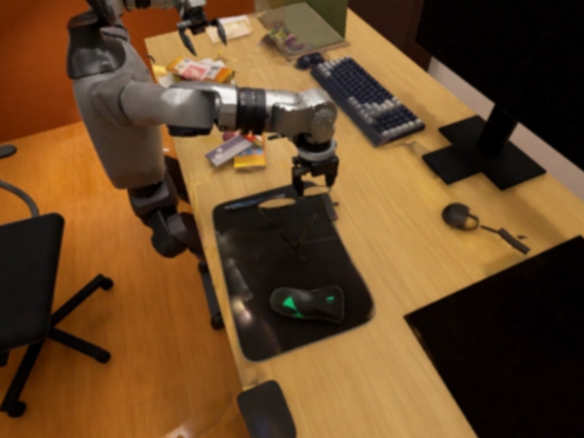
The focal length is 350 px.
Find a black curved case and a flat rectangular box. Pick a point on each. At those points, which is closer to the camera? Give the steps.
Black curved case: at (287, 303), depth ~ 62.6 cm
Flat rectangular box: at (224, 152), depth ~ 89.5 cm
Comparison: 62.6 < 89.5
Closer: black curved case
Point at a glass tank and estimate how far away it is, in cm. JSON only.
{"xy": [313, 8], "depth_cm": 112.3}
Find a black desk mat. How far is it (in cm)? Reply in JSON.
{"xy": [541, 396], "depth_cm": 54.3}
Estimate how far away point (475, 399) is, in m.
0.545
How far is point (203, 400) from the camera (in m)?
1.242
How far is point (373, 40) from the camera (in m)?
1.252
